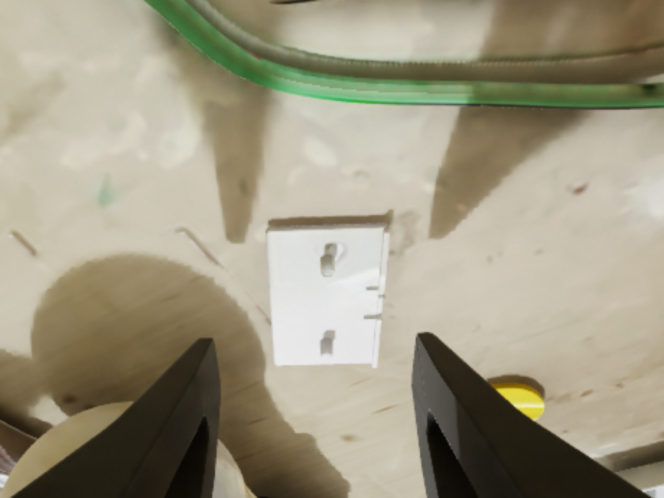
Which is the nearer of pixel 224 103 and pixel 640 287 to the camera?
pixel 224 103

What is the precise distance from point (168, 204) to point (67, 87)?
28mm

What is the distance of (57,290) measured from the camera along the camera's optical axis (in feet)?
0.42

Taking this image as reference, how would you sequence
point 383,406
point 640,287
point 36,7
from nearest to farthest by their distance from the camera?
1. point 36,7
2. point 640,287
3. point 383,406

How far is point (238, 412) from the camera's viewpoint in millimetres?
155

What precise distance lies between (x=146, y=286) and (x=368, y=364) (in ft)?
0.19

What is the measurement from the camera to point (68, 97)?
0.331 feet

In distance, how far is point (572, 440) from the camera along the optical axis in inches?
6.62

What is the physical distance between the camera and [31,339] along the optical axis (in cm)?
13.6

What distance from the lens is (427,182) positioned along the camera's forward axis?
0.376ft

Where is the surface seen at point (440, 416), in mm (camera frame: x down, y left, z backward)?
(26, -17, -90)

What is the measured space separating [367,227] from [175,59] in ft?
0.16

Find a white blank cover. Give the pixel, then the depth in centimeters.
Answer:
(326, 299), 12.9 centimeters

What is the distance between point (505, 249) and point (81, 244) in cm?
9.1

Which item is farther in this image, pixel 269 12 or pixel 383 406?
pixel 383 406

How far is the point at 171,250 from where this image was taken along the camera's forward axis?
12.2 centimetres

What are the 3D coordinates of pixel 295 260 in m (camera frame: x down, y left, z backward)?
(0.003, 0.008, -0.122)

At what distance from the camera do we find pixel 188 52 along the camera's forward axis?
9.7 centimetres
